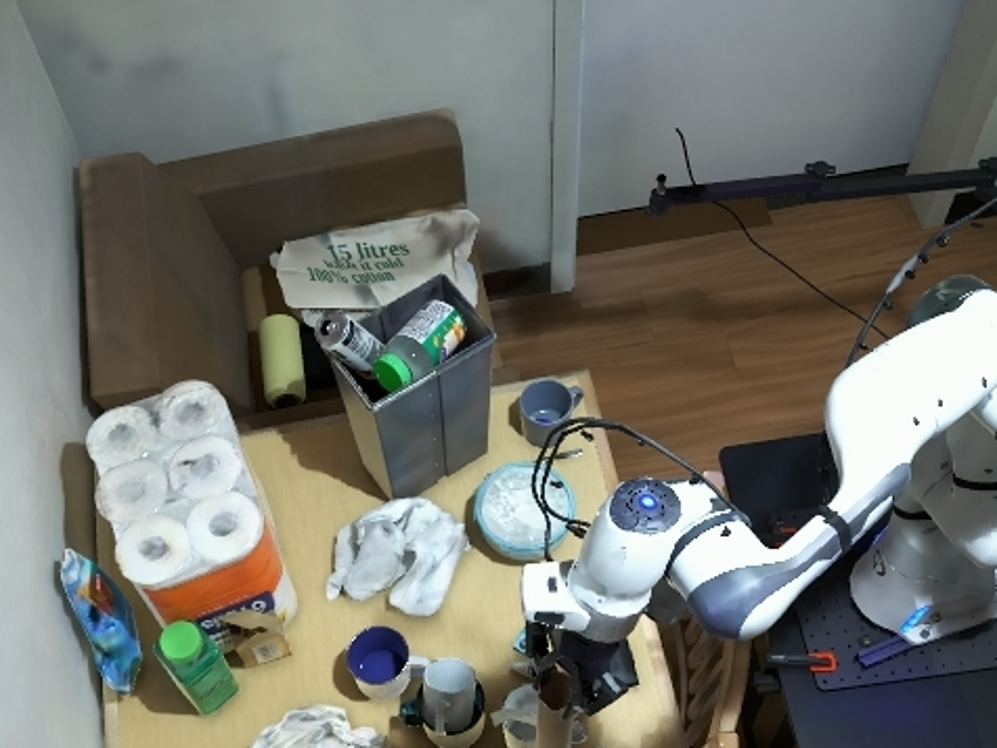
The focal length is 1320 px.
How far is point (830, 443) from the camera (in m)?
1.368
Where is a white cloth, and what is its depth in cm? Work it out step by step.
Position in the image: (407, 550)
Edge pixels: (337, 542), (457, 563)
Span in the image = √((457 − 337)² + (563 − 542)²) = 122 px
Physical span ≈ 20.1 cm
Distance from the camera = focal length × physical span ÷ span in the image = 1320 × 20.1 ÷ 122 = 217.5 cm
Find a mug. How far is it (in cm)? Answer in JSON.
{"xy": [470, 734], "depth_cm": 196.7}
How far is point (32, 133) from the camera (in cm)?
234.5
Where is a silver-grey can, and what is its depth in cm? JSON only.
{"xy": [346, 338], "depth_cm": 189.1}
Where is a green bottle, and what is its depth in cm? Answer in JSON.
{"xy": [200, 682], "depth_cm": 197.7}
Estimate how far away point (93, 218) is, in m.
2.505
